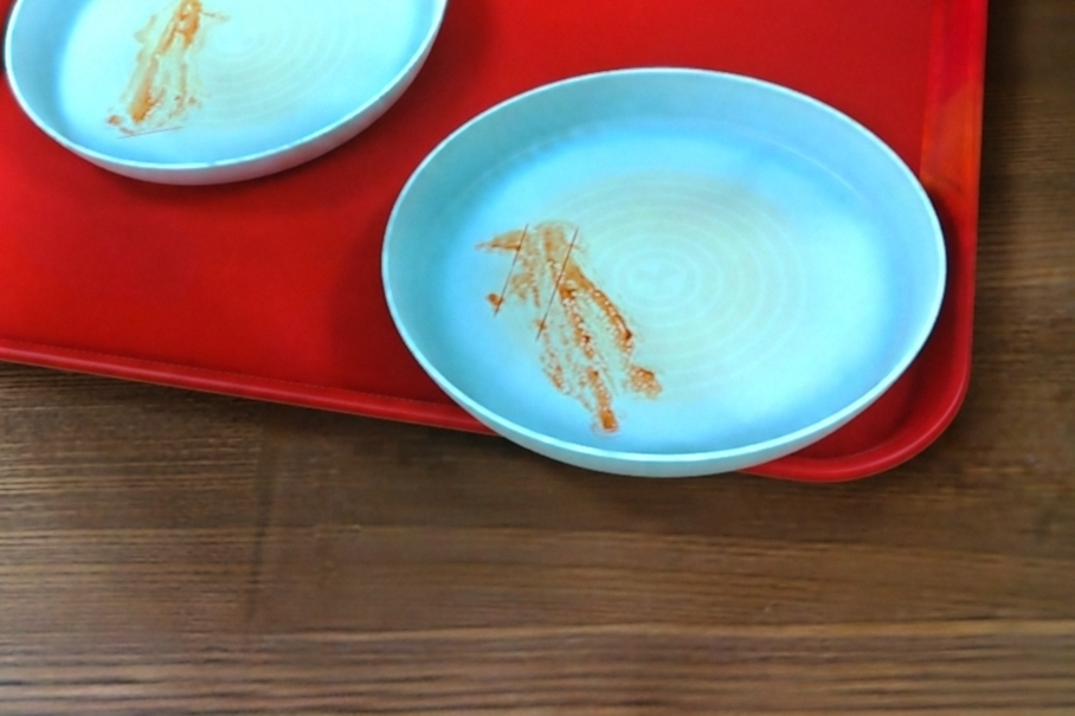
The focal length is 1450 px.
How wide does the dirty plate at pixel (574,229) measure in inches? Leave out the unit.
7.3
